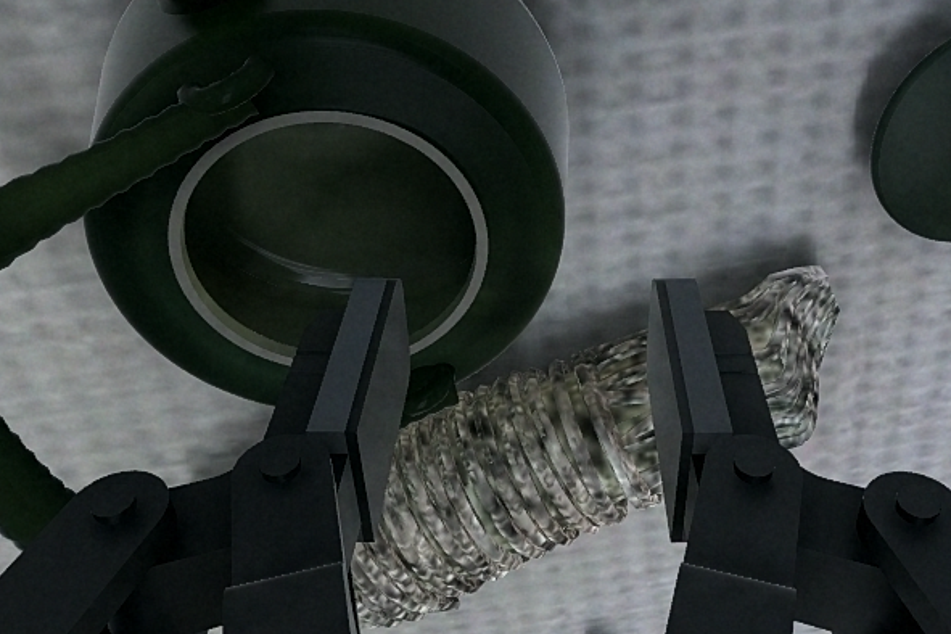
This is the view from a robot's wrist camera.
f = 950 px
How far should you strafe to line up with the dark green teapot at pixel column 287, row 113? Answer in inches. Leave out the unit. Count right as positive.
Answer:
-1.6
how much further does the gripper need to advance to be level with the dark green teapot at pixel column 287, row 113
Answer in inches. Leave out the unit.
Answer:
0.8
Check whether the point at column 113, row 53 lies right of the TCP.
Answer:
No.
How far forward, along the gripper's axis, is the point at column 145, row 306 from the tips of the jaws? Answer in inches. Leave out the unit.
Answer:
0.7
How far ahead, along the approach direction, is the point at column 94, row 351 from the gripper fingers? Answer in inches. Leave out the unit.
Answer:
2.7
how far ahead of the gripper tips is the point at column 113, row 53 along its axis
Answer in inches. Leave out the unit.
Answer:
1.8
Tell me whether the point at column 94, row 351 sits left of the fingers.
Answer:
Yes.
